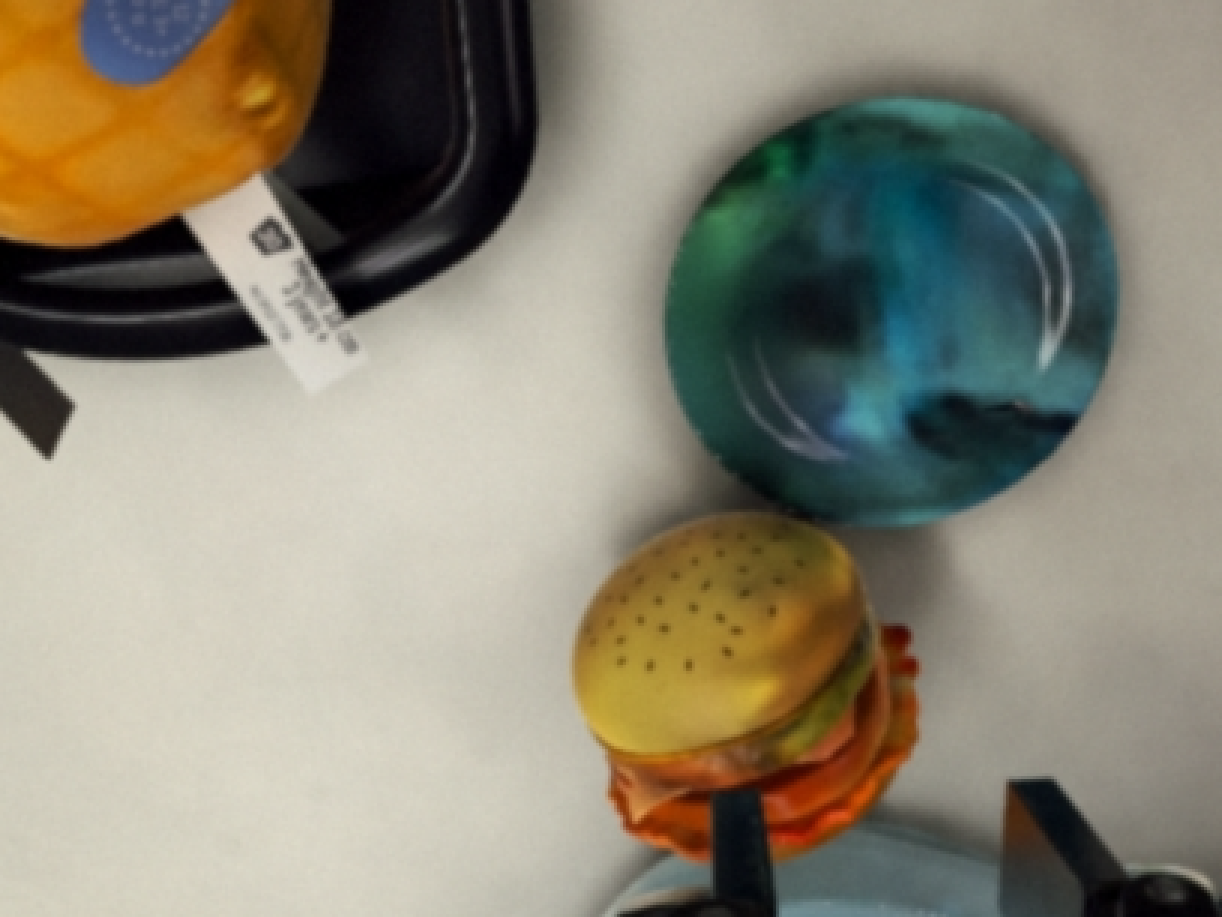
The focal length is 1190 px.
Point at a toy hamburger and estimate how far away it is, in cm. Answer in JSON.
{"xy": [699, 624], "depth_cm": 24.0}
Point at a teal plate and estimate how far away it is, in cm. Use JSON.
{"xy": [837, 253], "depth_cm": 24.8}
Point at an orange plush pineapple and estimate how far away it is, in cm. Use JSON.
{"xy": [22, 82], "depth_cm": 15.0}
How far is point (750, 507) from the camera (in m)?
0.29
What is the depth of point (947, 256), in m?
0.25
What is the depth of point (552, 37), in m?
0.23
